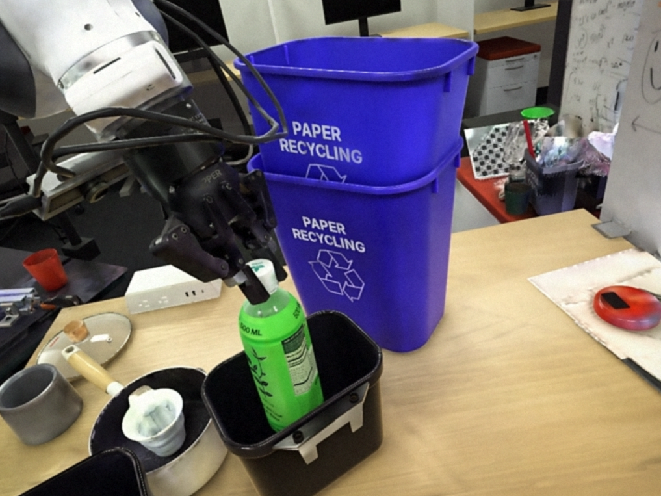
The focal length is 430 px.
The distance between the lens and the red disc at x=648, y=313 is 65.2 cm.
The red tumbler at x=50, y=279 has a depth from the camera of 104.3 cm.
Of the surface at x=445, y=279 and the surface at x=532, y=196, the lower depth value goes to the surface at x=445, y=279.
From the lens, the surface at x=446, y=52 is about 57.3 cm away.
The depth of the surface at x=142, y=21 is 32.2 cm.
